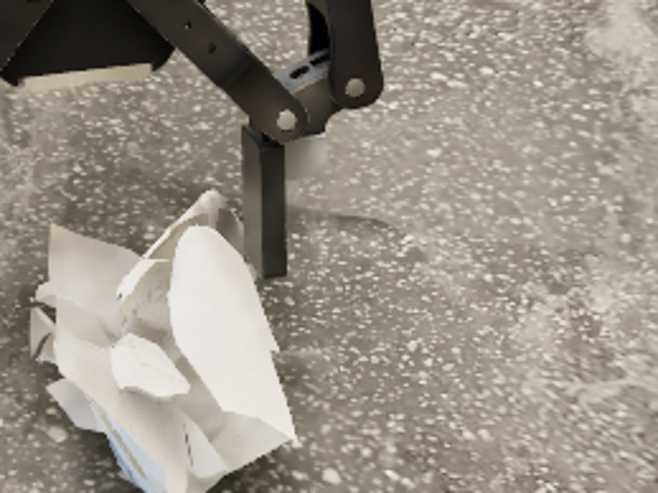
From where this photo was taken, how far away is the spot at (x=519, y=47)? Answer in centimetres.
About 85.8 centimeters from the camera.
Less than 100 centimeters from the camera: is that where the small crumpled white paper seen at (x=184, y=334) is?
Yes.
the camera and the spot at (x=638, y=72) less than 100 centimeters apart?
Yes.
Can you tell how far the spot at (x=410, y=362) is from the camera? Answer in centimetres.
Its depth is about 73.5 centimeters.
Which has more distance from the camera: the spot at (x=171, y=174) or the spot at (x=362, y=69)?
the spot at (x=171, y=174)
For the log: distance between the spot at (x=362, y=69) and the small crumpled white paper seen at (x=184, y=334)? Answer in centimetres.
Best guess: 8.1 centimeters.
